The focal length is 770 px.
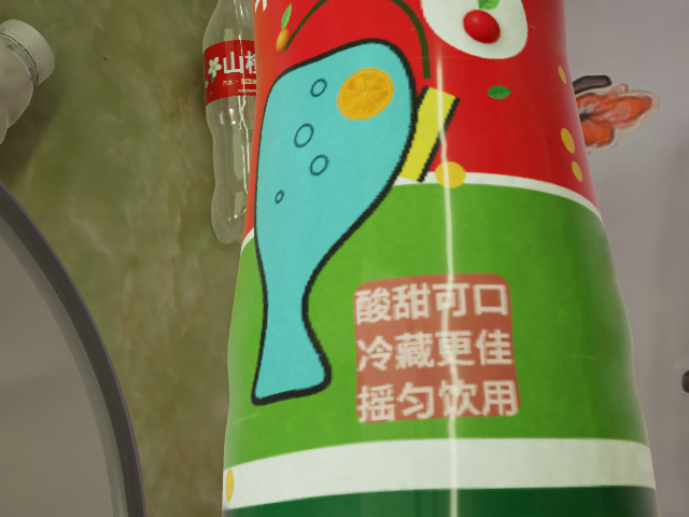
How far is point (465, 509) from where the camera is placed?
0.276 ft

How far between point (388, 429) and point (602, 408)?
0.027 metres

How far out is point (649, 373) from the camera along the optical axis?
543 millimetres

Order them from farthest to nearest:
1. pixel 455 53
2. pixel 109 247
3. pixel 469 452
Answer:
pixel 109 247 → pixel 455 53 → pixel 469 452

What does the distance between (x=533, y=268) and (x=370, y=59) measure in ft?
0.125

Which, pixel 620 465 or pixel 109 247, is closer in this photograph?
pixel 620 465

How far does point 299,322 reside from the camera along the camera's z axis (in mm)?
98

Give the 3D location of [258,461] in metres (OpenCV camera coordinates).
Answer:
(-0.011, 0.025, 0.097)

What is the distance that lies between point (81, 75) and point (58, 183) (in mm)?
84

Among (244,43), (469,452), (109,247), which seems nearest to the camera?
(469,452)

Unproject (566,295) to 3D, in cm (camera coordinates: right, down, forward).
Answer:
(2.8, 0.5, 9.7)

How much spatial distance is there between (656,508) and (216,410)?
533mm

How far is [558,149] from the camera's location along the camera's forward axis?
11.0cm

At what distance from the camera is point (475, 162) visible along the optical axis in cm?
10.2

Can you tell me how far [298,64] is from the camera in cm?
11.7

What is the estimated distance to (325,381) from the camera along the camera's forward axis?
94mm

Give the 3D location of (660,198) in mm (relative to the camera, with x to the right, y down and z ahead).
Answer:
(249, -47, 608)

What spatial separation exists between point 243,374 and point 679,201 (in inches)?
22.24

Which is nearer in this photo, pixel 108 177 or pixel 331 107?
pixel 331 107

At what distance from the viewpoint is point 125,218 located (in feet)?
1.842

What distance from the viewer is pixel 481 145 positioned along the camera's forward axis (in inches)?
4.06

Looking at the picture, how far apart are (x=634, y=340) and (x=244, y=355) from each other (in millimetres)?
510

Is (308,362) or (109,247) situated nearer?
(308,362)
